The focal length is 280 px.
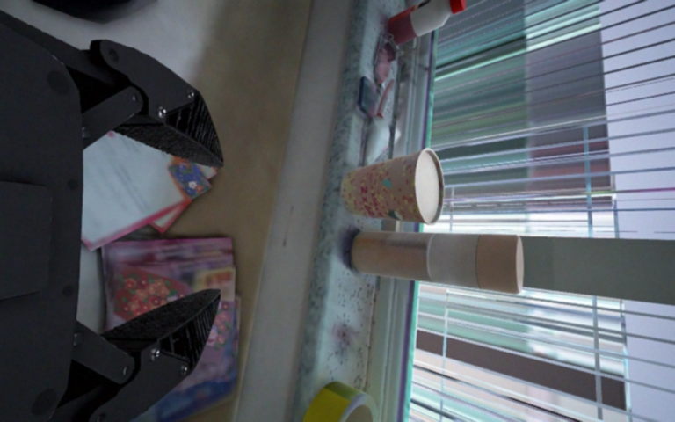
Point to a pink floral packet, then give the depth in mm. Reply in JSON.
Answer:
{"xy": [144, 244], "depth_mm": 349}

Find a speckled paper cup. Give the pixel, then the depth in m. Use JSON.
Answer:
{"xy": [409, 192], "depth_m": 0.312}

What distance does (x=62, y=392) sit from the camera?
0.061 metres

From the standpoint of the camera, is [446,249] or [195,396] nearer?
[446,249]

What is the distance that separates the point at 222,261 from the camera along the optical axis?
426 millimetres

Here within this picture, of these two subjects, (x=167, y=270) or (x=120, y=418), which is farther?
(x=167, y=270)

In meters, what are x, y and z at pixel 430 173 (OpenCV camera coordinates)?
(0.117, -0.047, 0.355)

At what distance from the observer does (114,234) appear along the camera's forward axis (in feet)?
1.064

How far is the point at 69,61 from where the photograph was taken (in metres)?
0.081

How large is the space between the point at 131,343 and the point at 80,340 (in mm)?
34

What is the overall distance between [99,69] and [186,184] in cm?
32.9

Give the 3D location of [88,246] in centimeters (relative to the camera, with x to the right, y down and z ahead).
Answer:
(-27.2, 3.9, 30.6)

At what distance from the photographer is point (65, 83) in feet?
0.203

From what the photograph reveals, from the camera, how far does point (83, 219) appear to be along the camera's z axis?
0.303m

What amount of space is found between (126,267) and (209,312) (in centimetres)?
25.3

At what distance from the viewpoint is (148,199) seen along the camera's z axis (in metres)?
0.352

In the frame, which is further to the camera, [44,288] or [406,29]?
[406,29]

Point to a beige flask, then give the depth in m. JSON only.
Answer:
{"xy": [453, 267], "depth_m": 0.310}

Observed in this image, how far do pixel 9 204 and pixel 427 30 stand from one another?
0.569m

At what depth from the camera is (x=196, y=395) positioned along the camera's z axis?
394mm

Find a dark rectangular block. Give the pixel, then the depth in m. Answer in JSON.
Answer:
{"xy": [368, 101], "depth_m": 0.426}
